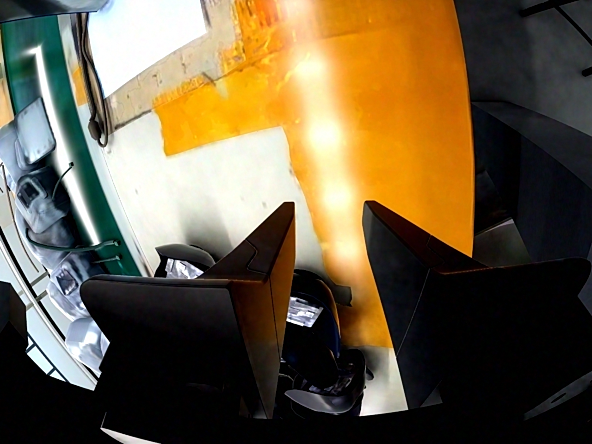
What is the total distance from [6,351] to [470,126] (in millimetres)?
220

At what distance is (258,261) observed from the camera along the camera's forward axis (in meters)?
0.066

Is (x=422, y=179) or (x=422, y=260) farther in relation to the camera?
(x=422, y=179)

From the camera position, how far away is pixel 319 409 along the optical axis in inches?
9.83

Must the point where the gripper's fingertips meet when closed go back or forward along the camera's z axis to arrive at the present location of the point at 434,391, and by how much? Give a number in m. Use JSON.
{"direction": "back", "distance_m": 0.054}

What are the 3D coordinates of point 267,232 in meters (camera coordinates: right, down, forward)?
(-0.008, 0.003, 0.081)

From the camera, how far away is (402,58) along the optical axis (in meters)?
0.157

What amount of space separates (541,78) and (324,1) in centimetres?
88.9

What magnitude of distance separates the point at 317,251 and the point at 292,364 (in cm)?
10.6

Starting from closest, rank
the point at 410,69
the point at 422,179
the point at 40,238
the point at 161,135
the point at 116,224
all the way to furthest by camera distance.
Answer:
1. the point at 410,69
2. the point at 422,179
3. the point at 161,135
4. the point at 116,224
5. the point at 40,238

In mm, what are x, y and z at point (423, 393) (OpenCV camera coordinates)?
(33, 44, 62)

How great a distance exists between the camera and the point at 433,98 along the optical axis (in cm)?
16.1

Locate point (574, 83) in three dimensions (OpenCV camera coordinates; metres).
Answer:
(0.855, -0.427, 0.534)

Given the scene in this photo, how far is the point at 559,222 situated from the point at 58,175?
2.514ft

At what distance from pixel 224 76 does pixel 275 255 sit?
0.196 m

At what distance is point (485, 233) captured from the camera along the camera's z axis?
2.214 ft

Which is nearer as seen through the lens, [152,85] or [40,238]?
[152,85]

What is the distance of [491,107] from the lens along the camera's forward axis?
23.22 inches

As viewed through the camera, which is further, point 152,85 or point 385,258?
point 152,85

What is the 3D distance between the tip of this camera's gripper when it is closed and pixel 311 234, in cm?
14.0

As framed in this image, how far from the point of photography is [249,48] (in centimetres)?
19.2

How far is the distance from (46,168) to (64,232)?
0.136m

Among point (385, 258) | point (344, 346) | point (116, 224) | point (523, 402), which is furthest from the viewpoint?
point (116, 224)

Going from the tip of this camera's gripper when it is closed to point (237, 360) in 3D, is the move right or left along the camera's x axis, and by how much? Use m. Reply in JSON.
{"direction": "left", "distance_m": 0.023}

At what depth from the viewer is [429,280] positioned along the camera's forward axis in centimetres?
6.1

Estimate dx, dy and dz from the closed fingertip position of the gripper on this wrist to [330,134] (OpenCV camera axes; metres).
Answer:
(0.012, -0.059, 0.090)

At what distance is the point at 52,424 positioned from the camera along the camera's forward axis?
3.4 centimetres
